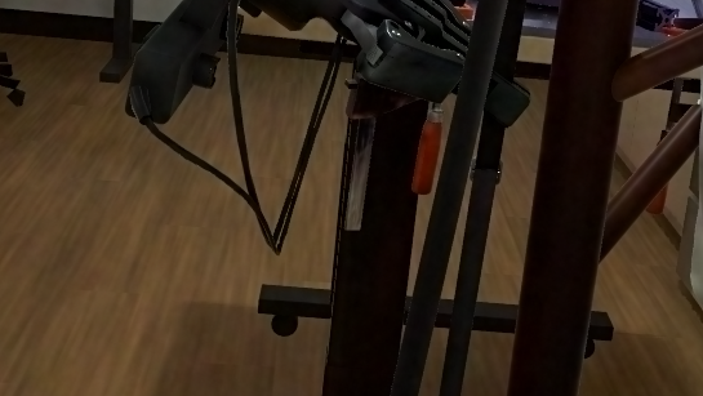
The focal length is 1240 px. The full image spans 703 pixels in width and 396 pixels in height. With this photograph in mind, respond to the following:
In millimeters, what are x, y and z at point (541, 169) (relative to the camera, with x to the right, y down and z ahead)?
(98, -15, 636)

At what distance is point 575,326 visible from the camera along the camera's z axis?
0.651 m

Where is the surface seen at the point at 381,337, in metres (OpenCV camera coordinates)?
(0.033, 0.152, 1.355)

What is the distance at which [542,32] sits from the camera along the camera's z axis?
3.914 ft

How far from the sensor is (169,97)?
641 millimetres

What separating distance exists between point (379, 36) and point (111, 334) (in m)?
2.046

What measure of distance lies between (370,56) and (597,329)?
176.3cm

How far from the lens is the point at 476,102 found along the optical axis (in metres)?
0.578

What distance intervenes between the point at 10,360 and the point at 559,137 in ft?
6.546

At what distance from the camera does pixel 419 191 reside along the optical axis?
124.8 centimetres

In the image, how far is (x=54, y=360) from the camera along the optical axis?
245.1cm

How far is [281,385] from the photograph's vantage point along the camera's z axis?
242.0 centimetres

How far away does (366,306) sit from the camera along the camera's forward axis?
4.407ft

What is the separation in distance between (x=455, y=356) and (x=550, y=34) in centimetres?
51.7

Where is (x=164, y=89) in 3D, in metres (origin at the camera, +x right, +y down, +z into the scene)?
(-0.094, -0.055, 0.638)

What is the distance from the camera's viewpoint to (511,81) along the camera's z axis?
682mm
